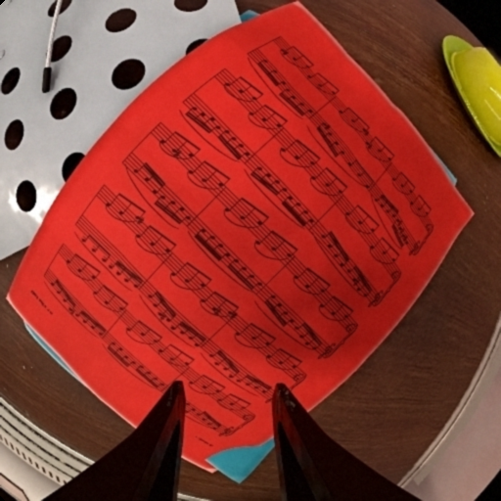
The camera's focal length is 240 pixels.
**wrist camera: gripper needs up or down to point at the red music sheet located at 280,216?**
up

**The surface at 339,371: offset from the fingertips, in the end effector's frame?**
right by 6.8 cm, down by 3.9 cm, forward by 3.7 cm

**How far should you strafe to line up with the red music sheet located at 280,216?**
right by 2.8 cm

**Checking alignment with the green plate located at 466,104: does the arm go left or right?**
right

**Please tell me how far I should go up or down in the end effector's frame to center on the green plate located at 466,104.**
up by 15.8 cm

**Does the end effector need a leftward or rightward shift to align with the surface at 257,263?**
right

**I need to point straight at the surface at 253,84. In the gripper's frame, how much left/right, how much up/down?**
right by 1.5 cm, up by 12.6 cm

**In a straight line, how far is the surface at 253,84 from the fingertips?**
approximately 14.6 cm

